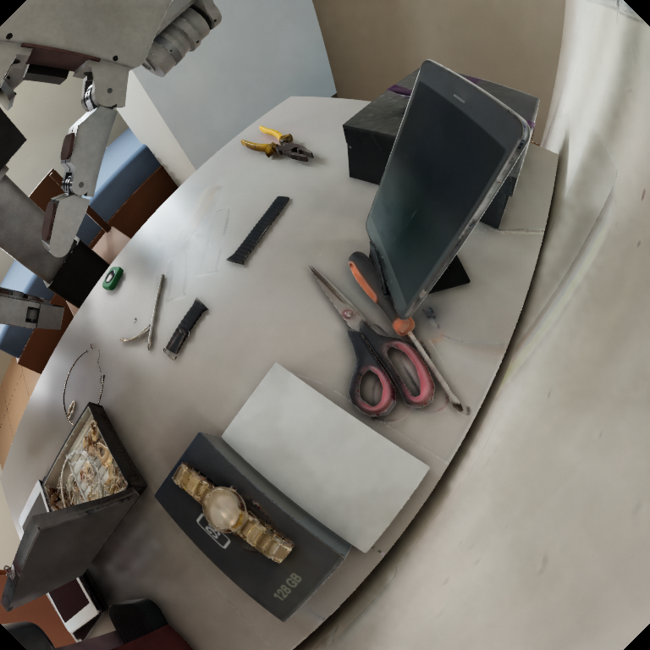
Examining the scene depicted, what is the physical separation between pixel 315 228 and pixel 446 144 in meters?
0.239

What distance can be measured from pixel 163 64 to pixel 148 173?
1665 mm

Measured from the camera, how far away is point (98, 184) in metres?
1.415

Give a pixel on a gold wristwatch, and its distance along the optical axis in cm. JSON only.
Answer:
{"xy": [216, 503], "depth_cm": 20.7}

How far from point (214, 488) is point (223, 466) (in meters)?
0.023

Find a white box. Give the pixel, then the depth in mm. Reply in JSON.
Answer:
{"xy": [311, 469], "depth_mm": 243}

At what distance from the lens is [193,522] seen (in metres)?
0.214

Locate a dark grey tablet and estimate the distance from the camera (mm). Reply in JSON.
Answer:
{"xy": [419, 218], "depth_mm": 234}

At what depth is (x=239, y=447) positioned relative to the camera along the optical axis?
0.867 feet

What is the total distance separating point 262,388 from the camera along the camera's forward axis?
0.935 feet

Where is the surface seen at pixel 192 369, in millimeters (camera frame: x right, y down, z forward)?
(-163, 55, 347)

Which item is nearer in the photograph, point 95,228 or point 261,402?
point 261,402

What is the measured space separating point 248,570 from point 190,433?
17.3 centimetres

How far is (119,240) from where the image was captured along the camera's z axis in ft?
3.417

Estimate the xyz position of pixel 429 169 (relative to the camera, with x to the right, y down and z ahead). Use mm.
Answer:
(82, -122, 207)

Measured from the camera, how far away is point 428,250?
8.93 inches

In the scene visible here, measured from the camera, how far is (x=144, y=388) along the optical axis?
35.2 cm

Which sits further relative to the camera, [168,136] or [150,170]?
[150,170]

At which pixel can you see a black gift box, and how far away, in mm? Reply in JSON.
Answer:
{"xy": [367, 161], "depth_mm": 381}

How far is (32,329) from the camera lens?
1298 mm

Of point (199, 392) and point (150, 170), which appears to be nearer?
point (199, 392)

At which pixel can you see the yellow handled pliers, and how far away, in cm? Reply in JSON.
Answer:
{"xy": [283, 140], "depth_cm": 48.9}

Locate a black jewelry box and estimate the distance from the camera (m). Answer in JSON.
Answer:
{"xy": [60, 533], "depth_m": 0.143}
